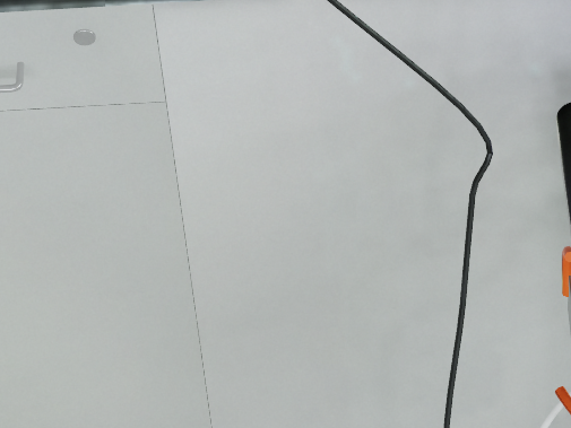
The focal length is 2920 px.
> Let me know whether the spot at pixel column 283, row 153 is farther from the camera than 1 m.
Yes.
> camera to the spot at pixel column 247, row 171 distance pls
In m, please.
3.01 m.
> Estimate how far from the lens the spot at pixel column 162, row 273 is. In m, please.
3.14 m.
